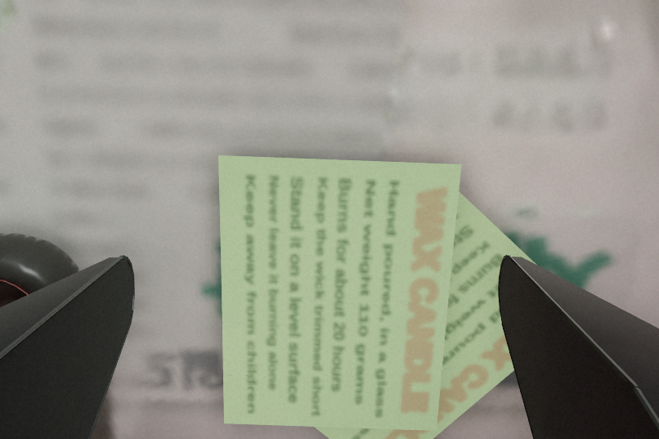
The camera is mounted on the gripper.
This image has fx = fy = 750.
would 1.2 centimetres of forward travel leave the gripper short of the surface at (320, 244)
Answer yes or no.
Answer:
yes
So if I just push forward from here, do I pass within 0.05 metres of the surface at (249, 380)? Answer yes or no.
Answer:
yes
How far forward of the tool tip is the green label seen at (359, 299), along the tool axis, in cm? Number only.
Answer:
2.3
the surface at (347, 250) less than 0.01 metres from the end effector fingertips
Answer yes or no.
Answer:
no
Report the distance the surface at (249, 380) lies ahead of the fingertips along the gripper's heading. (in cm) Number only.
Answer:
2.3
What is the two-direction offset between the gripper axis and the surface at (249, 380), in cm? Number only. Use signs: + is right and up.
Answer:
(-1.1, -2.8)
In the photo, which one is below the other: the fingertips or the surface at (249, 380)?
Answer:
the surface at (249, 380)
